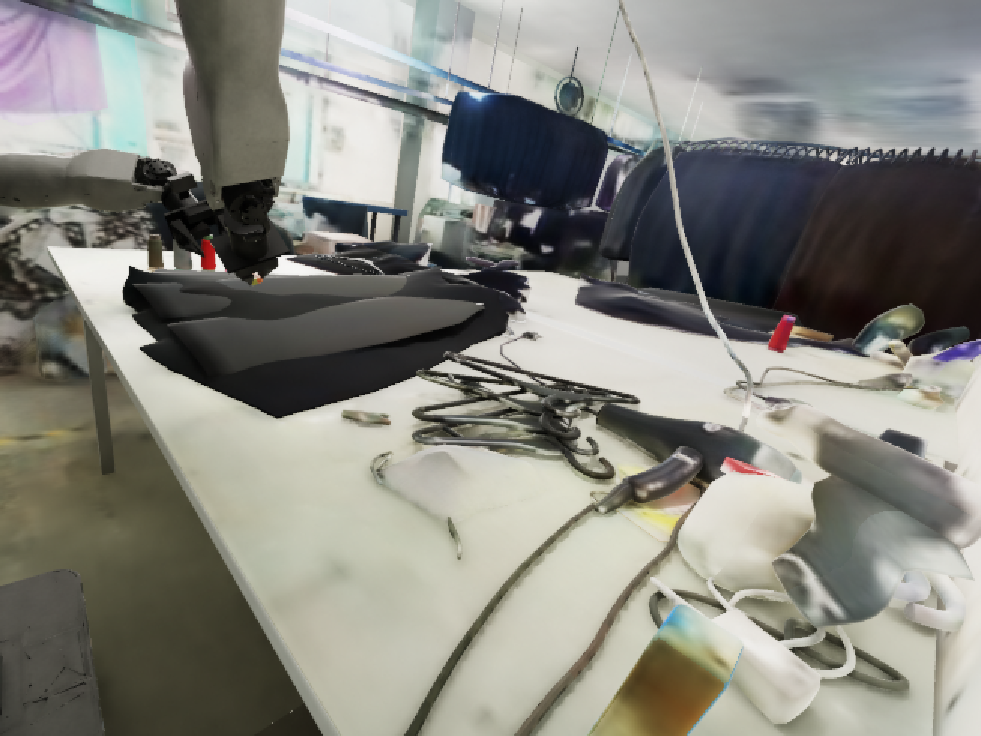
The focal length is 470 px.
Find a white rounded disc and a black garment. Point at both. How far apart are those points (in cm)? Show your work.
White rounded disc: at (756, 526), depth ≈ 45.8 cm
Black garment: at (392, 322), depth ≈ 104.5 cm
Gap in the image plane ≈ 48.9 cm
Depth gap = 104.5 - 45.8 = 58.7 cm
Straight-line distance = √(gap in the image plane² + depth gap²) = √(48.9² + 58.7²) = 76.4 cm
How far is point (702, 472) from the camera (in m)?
0.659
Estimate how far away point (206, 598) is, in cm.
129.9
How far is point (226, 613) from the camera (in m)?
1.265
